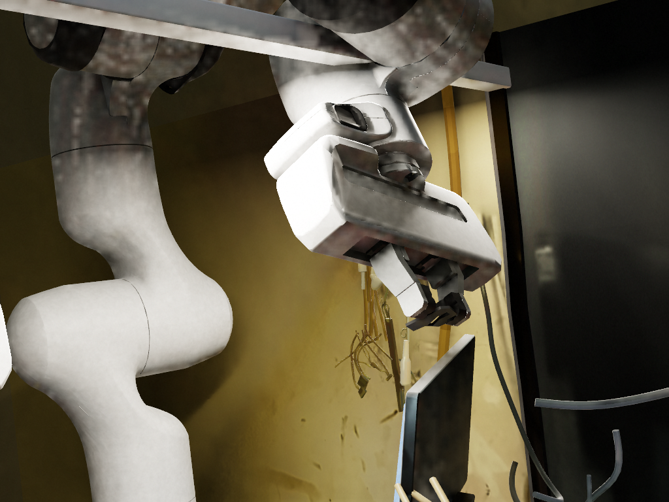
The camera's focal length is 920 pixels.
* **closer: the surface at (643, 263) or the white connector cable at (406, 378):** The surface at (643, 263)
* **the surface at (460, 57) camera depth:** 0.680m
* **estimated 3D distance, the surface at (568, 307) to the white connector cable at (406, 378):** 0.187m
